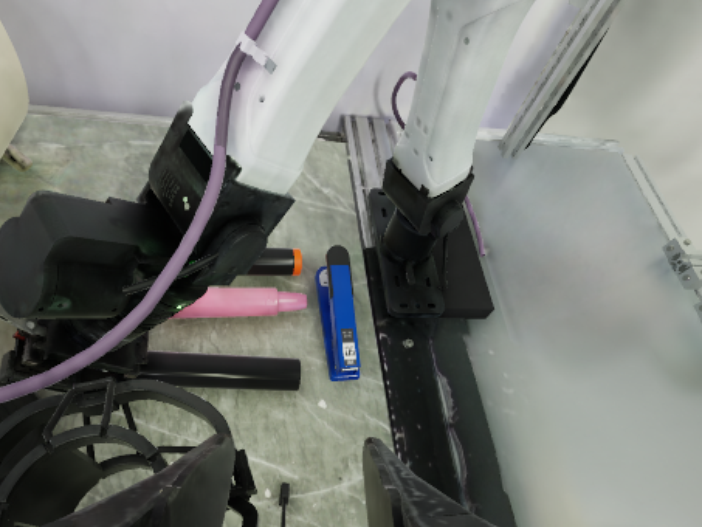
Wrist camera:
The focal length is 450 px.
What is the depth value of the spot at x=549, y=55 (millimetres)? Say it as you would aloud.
seven hundred sixty-five millimetres
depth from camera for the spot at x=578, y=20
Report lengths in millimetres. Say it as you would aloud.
six hundred sixty-four millimetres
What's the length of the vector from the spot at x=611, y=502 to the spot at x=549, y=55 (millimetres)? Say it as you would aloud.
six hundred fifty millimetres
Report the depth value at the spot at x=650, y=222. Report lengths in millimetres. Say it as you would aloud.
eight hundred two millimetres
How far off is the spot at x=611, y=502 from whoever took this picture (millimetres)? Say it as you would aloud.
four hundred seventy-one millimetres
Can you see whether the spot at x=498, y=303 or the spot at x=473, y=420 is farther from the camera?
the spot at x=498, y=303
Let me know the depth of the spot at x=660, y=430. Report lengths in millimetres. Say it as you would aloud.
five hundred forty-seven millimetres
